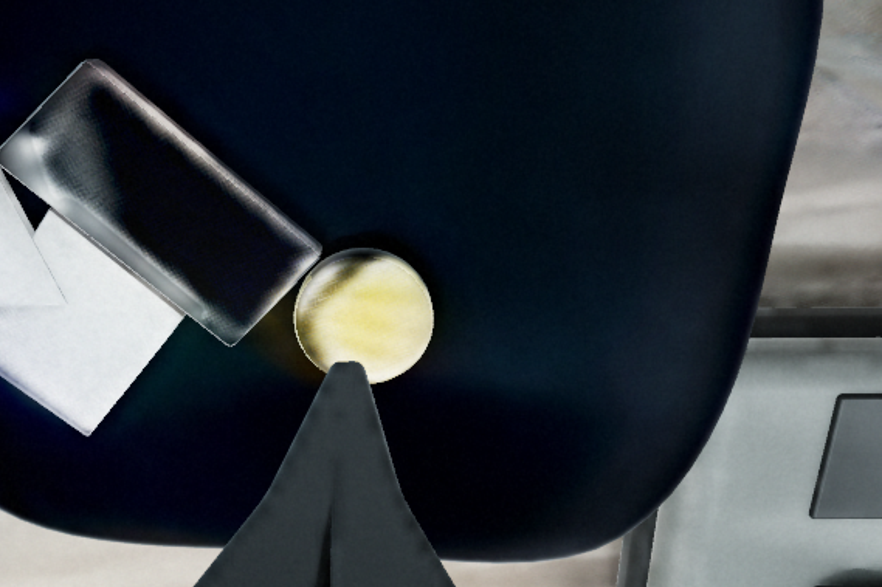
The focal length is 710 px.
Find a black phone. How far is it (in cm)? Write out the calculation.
Position in the image: (115, 151)
Edge pixels: (41, 105), (276, 302)
Apparent size = sqrt((276 - 41)**2 + (302 - 105)**2) = 307 px
True size ~ 15.9 cm
Distance = focal length * true size / apparent size = 710 * 15.9 / 307 = 36.8 cm
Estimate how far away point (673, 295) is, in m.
0.430
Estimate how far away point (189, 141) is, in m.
0.382
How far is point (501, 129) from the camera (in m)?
0.395
